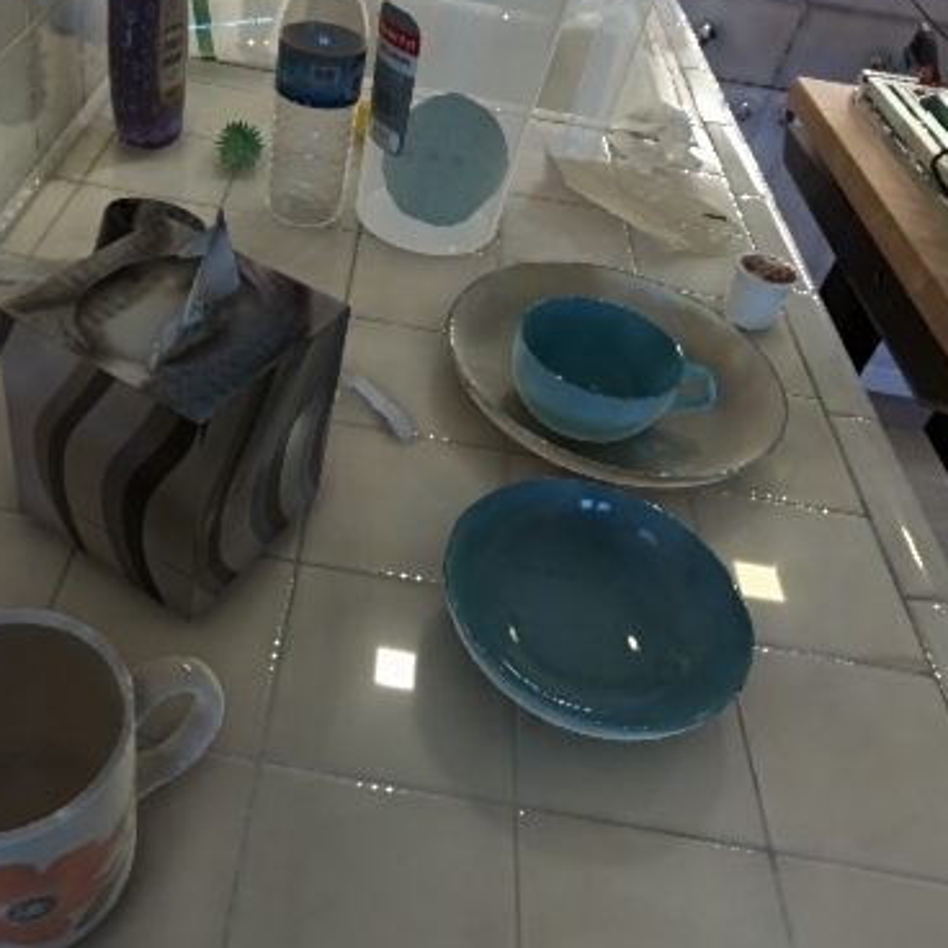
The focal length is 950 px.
Give me the width of the blue bowl at pixel (x=573, y=562), please.
Options: 268 mm | 146 mm
Answer: 146 mm
Give me the width of the small blue cup at pixel (x=598, y=387), please.
Options: 120 mm | 72 mm
Answer: 120 mm
Tell me which of the purple dish soap bottle at pixel (x=140, y=63) and the striped tissue box at pixel (x=233, y=392) is more distant from the lens.
Options: the striped tissue box | the purple dish soap bottle
Answer: the purple dish soap bottle
